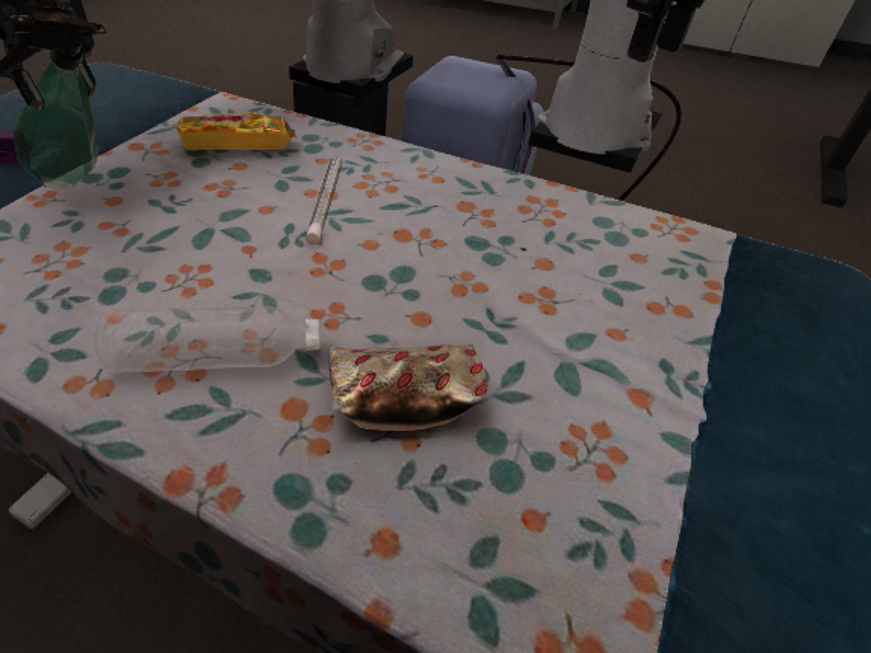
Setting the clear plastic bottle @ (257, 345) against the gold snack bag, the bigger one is the clear plastic bottle.
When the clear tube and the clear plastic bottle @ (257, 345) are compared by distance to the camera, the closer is the clear plastic bottle.
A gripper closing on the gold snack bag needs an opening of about 8.3 cm.
